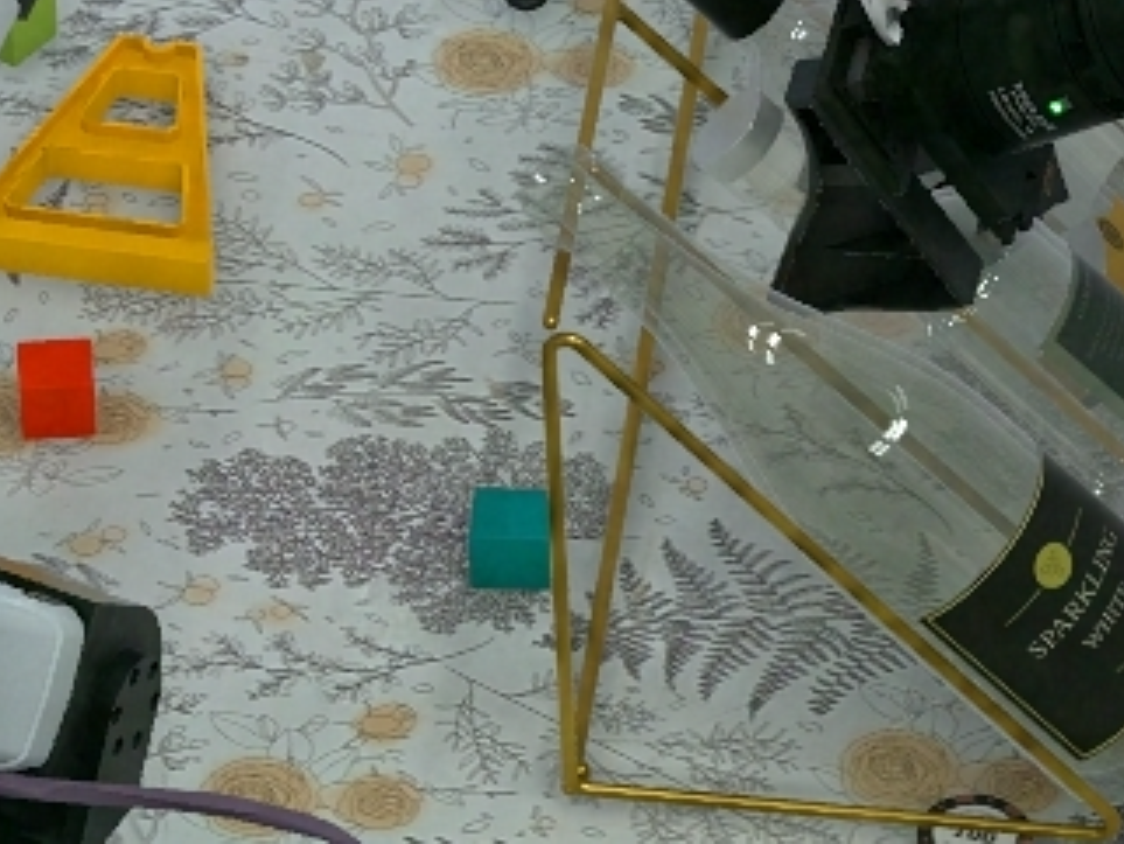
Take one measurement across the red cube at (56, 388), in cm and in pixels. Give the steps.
True size ≈ 3.5 cm
Edge pixels: (53, 339), (59, 437)
Apparent size = √((59 - 53)² + (437 - 339)²) = 98 px
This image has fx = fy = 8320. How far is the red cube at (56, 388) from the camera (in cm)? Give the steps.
Depth = focal length × true size / apparent size = 8320 × 3.5 / 98 = 297.1 cm
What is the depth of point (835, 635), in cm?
286.3
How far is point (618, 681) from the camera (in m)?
2.846
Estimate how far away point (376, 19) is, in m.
3.132
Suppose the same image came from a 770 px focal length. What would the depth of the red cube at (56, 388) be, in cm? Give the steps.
Depth = focal length × true size / apparent size = 770 × 3.5 / 98 = 27.5 cm
